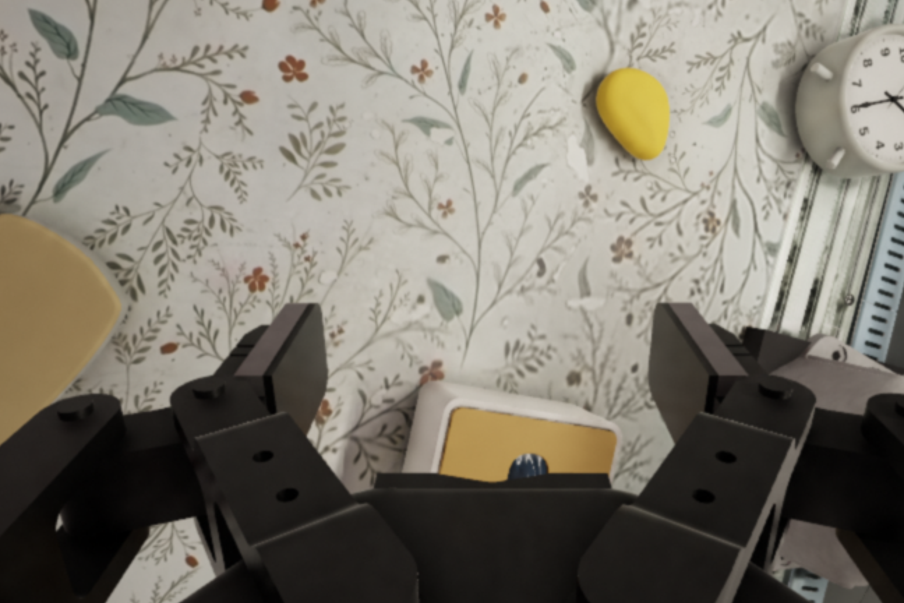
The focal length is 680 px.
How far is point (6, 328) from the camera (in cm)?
34.7
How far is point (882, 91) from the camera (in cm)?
49.6
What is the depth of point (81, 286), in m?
0.356
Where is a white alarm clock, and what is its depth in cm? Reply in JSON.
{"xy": [887, 70], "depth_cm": 49.5}
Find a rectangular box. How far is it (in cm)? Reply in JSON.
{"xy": [419, 455], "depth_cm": 42.2}
